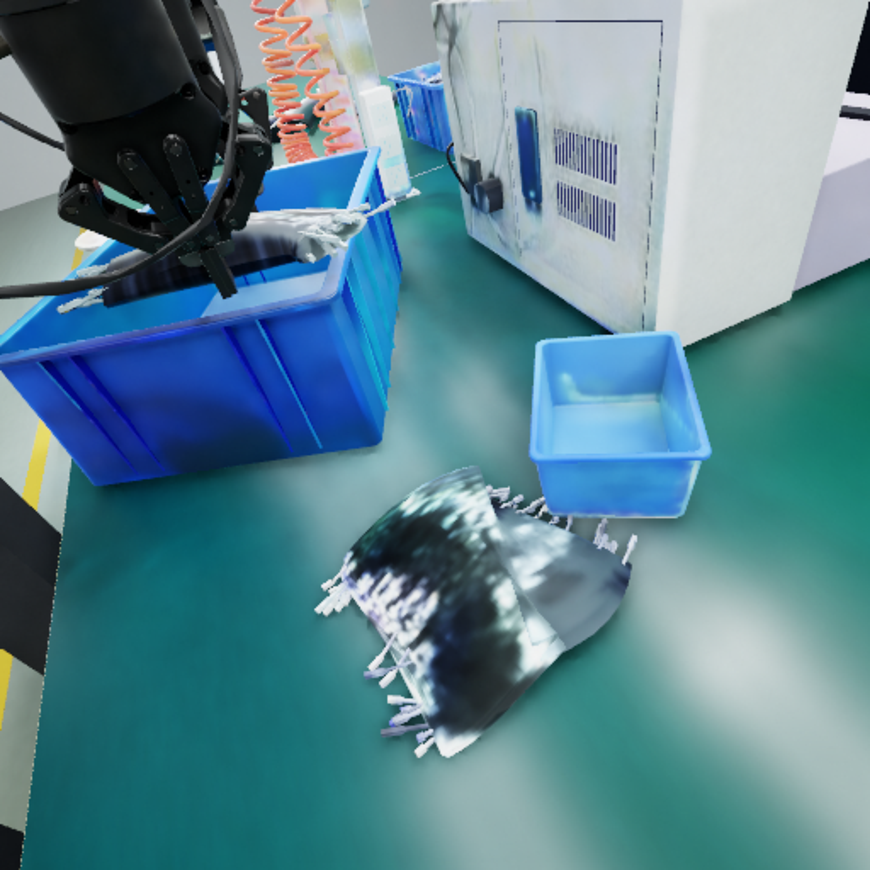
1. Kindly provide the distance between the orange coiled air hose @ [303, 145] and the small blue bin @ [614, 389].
About 100.5 cm, straight-line.
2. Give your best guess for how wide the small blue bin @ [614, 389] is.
It's about 11.9 cm across.
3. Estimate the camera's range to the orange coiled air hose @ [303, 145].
Estimated at 117.4 cm.
